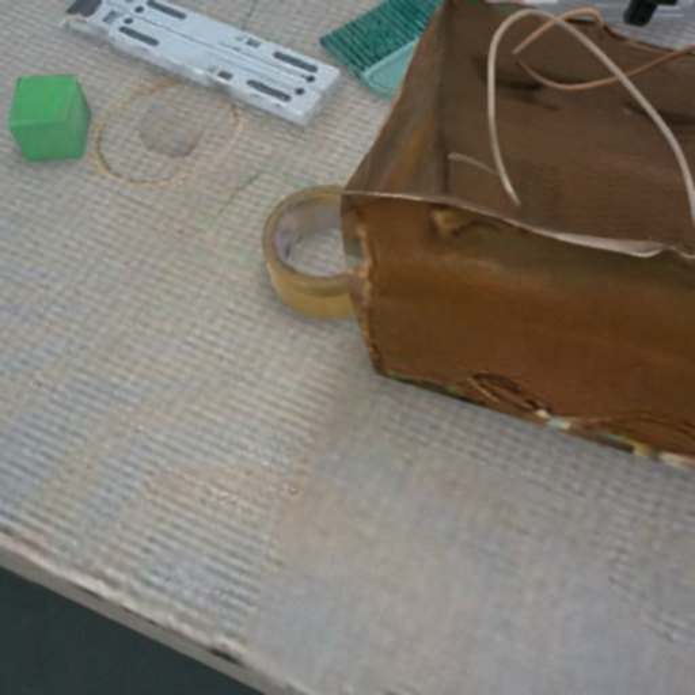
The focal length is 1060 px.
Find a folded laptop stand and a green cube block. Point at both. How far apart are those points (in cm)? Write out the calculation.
Folded laptop stand: pixel (133, 30), depth ≈ 100.3 cm
Green cube block: pixel (45, 107), depth ≈ 91.6 cm
Gap in the image plane ≈ 11.0 cm
Depth gap = 100.3 − 91.6 = 8.7 cm
Straight-line distance = √(gap in the image plane² + depth gap²) = √(11.0² + 8.7²) = 14.0 cm
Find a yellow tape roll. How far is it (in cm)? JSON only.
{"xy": [295, 215], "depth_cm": 85.4}
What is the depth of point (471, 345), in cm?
70.7
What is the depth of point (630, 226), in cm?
80.6
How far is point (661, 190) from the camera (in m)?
0.757
